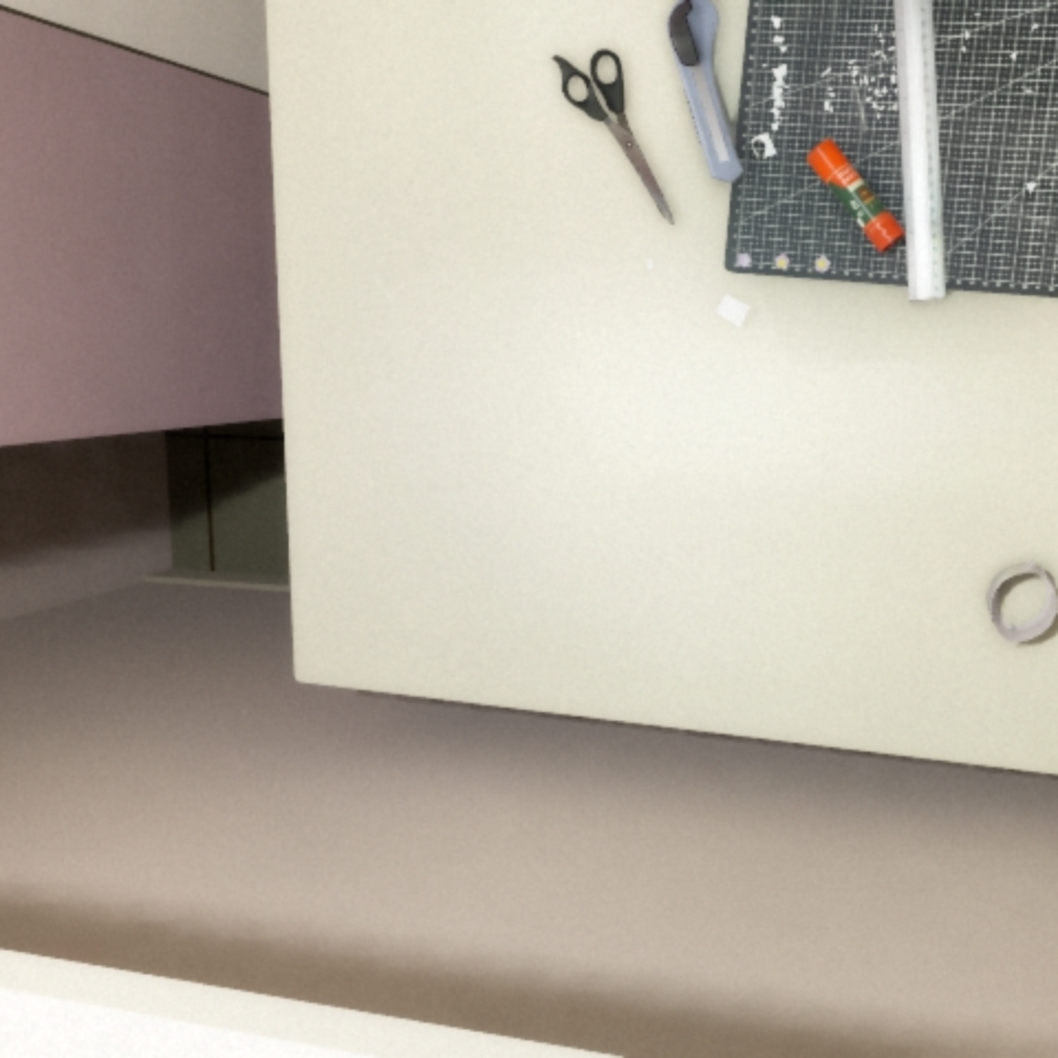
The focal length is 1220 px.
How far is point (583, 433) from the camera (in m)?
1.069
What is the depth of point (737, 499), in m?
1.039
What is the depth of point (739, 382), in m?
1.024
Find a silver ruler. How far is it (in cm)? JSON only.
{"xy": [920, 148], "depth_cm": 94.9}
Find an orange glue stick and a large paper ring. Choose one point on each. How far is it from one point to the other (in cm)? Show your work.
Orange glue stick: pixel (880, 225), depth: about 94.6 cm
Large paper ring: pixel (1001, 622), depth: about 99.2 cm
Offset in the image plane: about 33.0 cm
Depth offset = 99.2 - 94.6 = 4.6 cm
Straight-line distance = sqrt(offset in the image plane^2 + depth offset^2) = sqrt(33.0^2 + 4.6^2) = 33.3 cm
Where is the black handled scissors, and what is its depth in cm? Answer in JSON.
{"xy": [613, 91], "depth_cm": 100.8}
